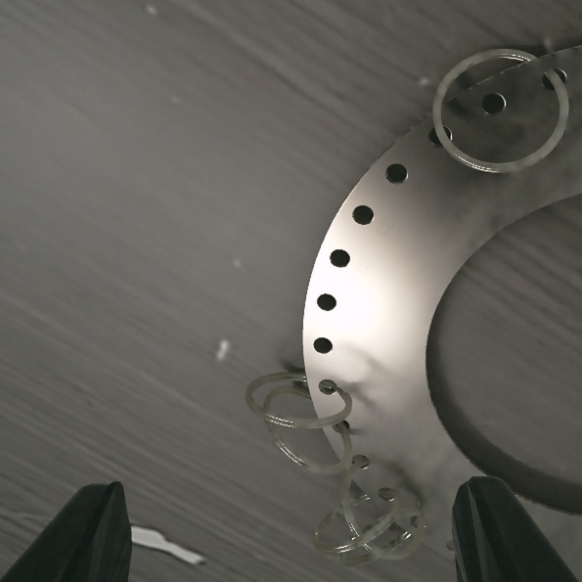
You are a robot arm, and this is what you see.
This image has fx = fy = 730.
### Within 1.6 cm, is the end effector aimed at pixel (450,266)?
Nope.

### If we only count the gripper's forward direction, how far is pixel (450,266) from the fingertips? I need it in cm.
6.0 cm.

